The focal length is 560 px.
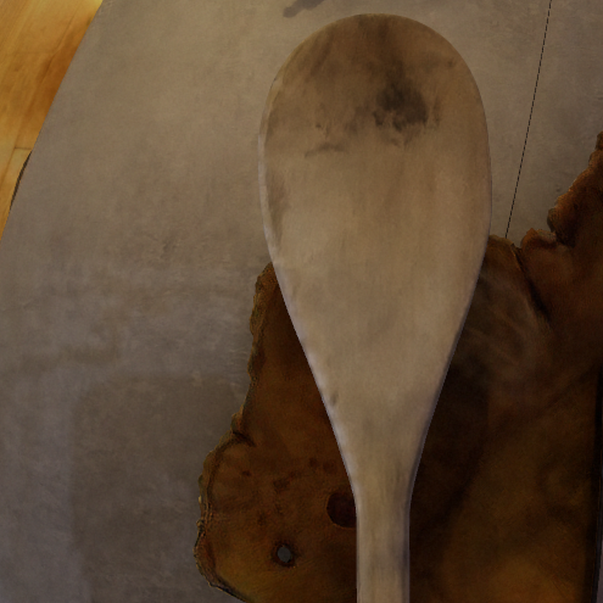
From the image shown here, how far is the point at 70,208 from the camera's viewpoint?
0.238m

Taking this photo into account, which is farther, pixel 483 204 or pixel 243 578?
pixel 243 578

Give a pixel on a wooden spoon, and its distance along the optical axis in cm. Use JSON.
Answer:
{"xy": [396, 202], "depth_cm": 12.0}

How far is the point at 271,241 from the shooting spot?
120mm

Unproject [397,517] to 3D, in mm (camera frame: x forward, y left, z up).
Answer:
(104, -19, -43)

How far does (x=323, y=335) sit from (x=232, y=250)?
0.379 ft

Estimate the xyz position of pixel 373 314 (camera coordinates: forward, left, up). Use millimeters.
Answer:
(115, -15, -3)

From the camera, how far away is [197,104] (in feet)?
0.775

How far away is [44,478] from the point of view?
0.220 meters

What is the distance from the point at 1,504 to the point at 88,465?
0.180 feet

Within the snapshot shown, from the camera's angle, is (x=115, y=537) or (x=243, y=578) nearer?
(x=243, y=578)

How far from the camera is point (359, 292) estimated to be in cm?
11.6

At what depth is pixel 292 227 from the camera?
12.0 cm

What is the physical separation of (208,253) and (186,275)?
0.012m

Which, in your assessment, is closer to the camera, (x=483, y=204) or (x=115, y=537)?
(x=483, y=204)

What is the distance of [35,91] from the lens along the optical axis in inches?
46.40

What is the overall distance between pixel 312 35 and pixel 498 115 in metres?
0.116

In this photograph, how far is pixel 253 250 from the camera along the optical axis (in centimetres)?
22.0
